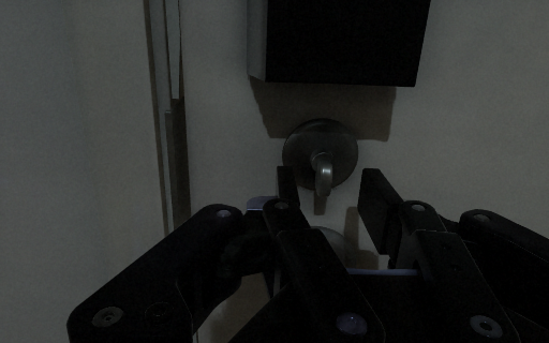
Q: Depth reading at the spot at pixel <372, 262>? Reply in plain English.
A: The distance between the lens and the spot at pixel <372, 262> is 23.1 centimeters.
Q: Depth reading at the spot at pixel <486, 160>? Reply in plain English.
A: The distance between the lens and the spot at pixel <486, 160> is 20.6 centimeters.
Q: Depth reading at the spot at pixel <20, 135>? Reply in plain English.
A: The distance between the lens and the spot at pixel <20, 135> is 18.9 centimeters.
